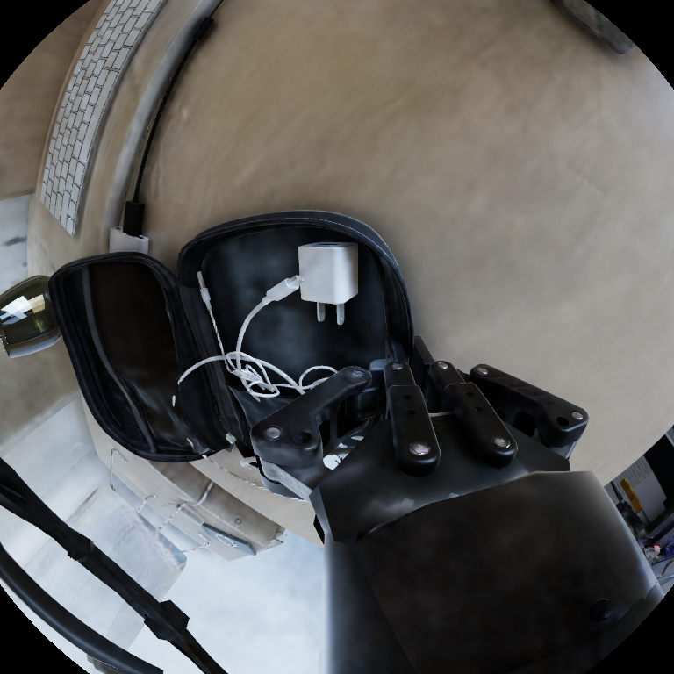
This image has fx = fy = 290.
Q1. How far off is the translucent rectangular box seen at (x=110, y=531) from whoever took this picture? Give it in cm. Answer in a sentence.
A1. From where the picture was taken, the translucent rectangular box seen at (x=110, y=531) is about 33.6cm away.

Q2. Straight-line distance, the black video cable seen at (x=133, y=215) to the coiled white cable seen at (x=249, y=377)? Give it in cm. Answer in a sentence.
A2. Going straight from the black video cable seen at (x=133, y=215) to the coiled white cable seen at (x=249, y=377) covers 17.2cm.

Q3. How far off is the white charging cable seen at (x=294, y=283) from whoever took this picture? Give it in cm. Answer in a sentence.
A3. Along the camera's viewing axis, the white charging cable seen at (x=294, y=283) is 14.9cm out.

